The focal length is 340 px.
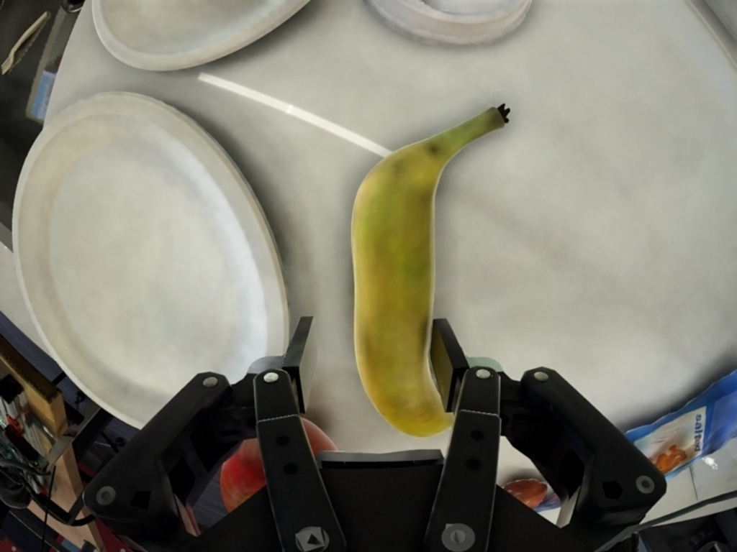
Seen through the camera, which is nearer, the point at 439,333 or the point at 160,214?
the point at 439,333

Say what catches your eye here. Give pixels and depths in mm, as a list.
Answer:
- banana (391, 365): 142 mm
- large white plate (104, 279): 167 mm

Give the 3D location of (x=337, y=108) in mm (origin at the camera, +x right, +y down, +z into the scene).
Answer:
(-14, -76, 138)

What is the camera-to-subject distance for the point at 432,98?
0.443 ft

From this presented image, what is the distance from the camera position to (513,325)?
0.175 meters

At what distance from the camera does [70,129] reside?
11.9 centimetres

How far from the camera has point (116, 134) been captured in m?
0.129

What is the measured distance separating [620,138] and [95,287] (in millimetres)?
327

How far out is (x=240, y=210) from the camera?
13.3 cm

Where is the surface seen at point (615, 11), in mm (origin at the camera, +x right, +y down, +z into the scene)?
(136, -146, 107)

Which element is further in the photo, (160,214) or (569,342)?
(569,342)

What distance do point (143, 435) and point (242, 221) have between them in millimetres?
94

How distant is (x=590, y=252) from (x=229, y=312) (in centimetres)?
20.2

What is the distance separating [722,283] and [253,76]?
13.93 inches

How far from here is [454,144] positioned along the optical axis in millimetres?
125

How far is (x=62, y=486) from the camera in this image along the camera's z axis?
1.206ft

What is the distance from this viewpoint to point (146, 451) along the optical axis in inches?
2.44

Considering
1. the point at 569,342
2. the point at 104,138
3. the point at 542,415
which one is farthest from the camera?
the point at 569,342
